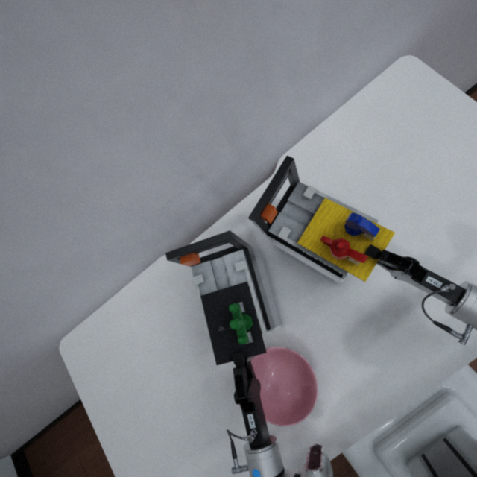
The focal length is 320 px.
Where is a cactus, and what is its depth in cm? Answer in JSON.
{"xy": [241, 321], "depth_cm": 52.6}
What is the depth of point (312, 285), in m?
0.723
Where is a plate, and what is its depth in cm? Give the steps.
Pixel: (217, 301)
Opposite edges: (208, 329), (257, 317)
Span in the image = √((257 - 208)² + (329 - 317)²) = 50 px
Actual span ≈ 9.5 cm
Distance = focal length · actual span / span in the image = 320 · 9.5 / 50 = 60.8 cm
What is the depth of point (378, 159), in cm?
73.8
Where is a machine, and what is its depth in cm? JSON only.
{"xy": [248, 266], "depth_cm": 60.5}
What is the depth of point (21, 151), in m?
0.389
